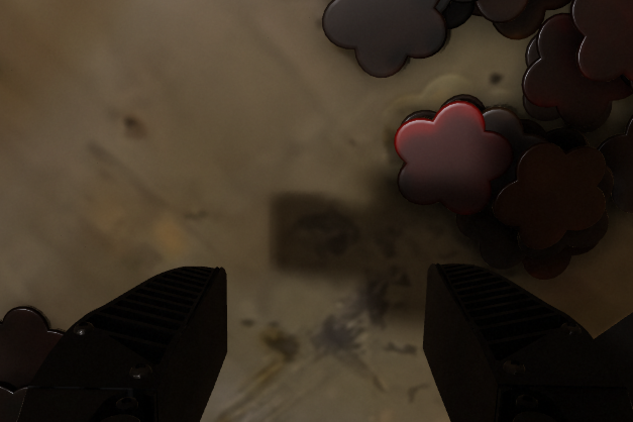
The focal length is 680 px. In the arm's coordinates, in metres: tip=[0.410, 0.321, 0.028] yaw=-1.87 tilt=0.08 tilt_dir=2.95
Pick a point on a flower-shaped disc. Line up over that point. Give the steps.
Flower-shaped disc: pixel (450, 171)
Going straight down, the gripper lands at: (324, 196)
Offset right in the picture ~ 0.045 m
Offset up in the picture ~ 0.015 m
Picture right, in the arm's axes = (cos(yaw), sin(yaw)) = (cos(-1.87), sin(-1.87)) = (-0.295, -0.956)
Picture up, in the arm's axes = (-sin(yaw), cos(yaw)) = (0.956, -0.295)
Move = offset right * picture right + offset up * picture up = 0.045 * (-0.295, -0.956) + 0.015 * (0.956, -0.295) = (0.001, -0.047) m
Target = tip + move = (0.410, 0.321) + (0.001, -0.047) = (0.411, 0.274) m
Length of the move = sqrt(0.001**2 + (-0.047)**2) = 0.047 m
Already lined up (within 0.02 m)? 0.047 >= 0.02, so no
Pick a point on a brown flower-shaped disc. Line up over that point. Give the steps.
Brown flower-shaped disc: pixel (576, 203)
Going straight down, the gripper lands at: (324, 196)
Offset right in the picture ~ 0.089 m
Offset up in the picture ~ 0.003 m
Picture right, in the arm's axes = (cos(yaw), sin(yaw)) = (cos(-1.87), sin(-1.87)) = (-0.295, -0.956)
Picture up, in the arm's axes = (-sin(yaw), cos(yaw)) = (0.956, -0.295)
Move = offset right * picture right + offset up * picture up = 0.089 * (-0.295, -0.956) + 0.003 * (0.956, -0.295) = (-0.023, -0.086) m
Target = tip + move = (0.410, 0.321) + (-0.023, -0.086) = (0.387, 0.235) m
Length of the move = sqrt((-0.023)**2 + (-0.086)**2) = 0.089 m
Already lined up (within 0.02 m)? 0.089 >= 0.02, so no
